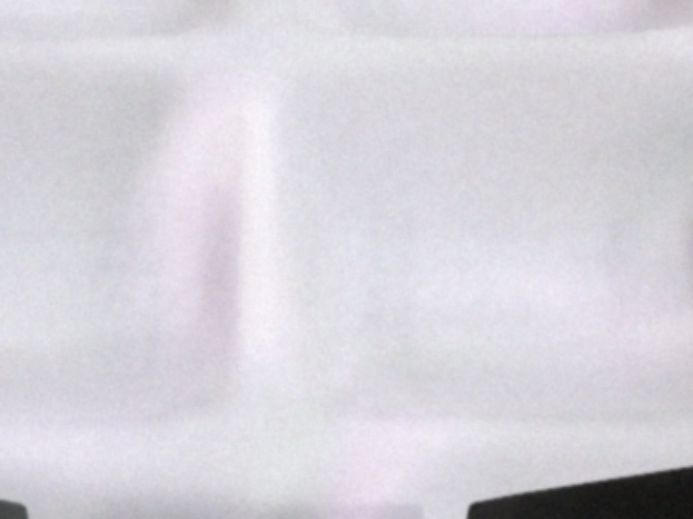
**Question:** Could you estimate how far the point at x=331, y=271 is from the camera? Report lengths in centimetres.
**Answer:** 12 centimetres

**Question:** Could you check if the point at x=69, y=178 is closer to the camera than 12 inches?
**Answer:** yes

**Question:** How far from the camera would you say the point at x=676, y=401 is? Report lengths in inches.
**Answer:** 4 inches

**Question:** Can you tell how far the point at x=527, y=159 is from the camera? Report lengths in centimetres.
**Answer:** 12 centimetres

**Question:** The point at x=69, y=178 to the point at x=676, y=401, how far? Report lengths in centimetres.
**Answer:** 6 centimetres

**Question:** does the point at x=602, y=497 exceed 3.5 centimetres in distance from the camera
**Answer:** yes

